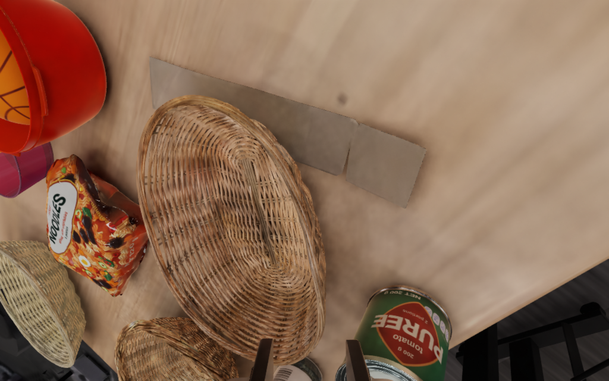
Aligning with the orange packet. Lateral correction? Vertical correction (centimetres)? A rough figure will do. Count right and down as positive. (-21, -2)
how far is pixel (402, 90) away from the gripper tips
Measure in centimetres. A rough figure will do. 16
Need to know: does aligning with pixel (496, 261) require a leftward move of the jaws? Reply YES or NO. NO
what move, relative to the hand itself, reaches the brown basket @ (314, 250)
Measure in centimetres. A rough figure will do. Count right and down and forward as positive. (0, -4, 5)
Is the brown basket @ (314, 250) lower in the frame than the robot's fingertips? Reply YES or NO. NO
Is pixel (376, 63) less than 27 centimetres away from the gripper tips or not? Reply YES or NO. YES
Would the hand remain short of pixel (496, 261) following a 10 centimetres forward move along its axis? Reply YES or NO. NO
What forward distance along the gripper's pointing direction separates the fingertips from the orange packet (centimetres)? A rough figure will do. 18
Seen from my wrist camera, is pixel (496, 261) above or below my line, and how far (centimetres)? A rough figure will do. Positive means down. -3
